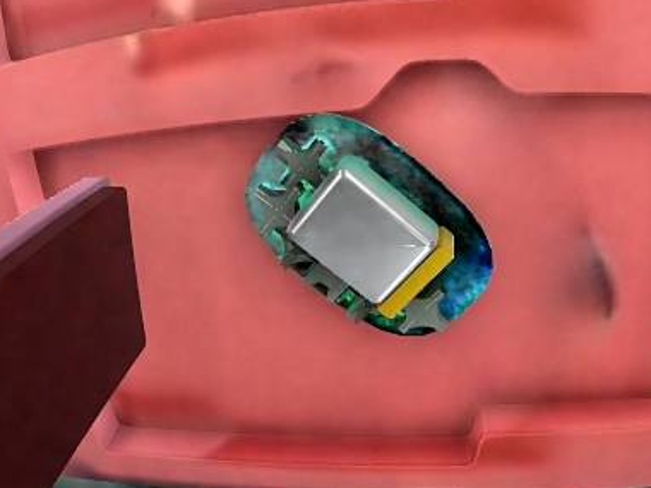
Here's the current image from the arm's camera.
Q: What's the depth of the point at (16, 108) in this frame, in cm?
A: approx. 11.9 centimeters
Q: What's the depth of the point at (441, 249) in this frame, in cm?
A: approx. 11.3 centimeters
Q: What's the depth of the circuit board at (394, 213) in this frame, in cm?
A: approx. 11.2 centimeters
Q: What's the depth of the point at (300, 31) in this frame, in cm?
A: approx. 10.3 centimeters
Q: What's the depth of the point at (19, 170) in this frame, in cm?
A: approx. 13.0 centimeters
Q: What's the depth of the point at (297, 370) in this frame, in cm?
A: approx. 14.5 centimeters
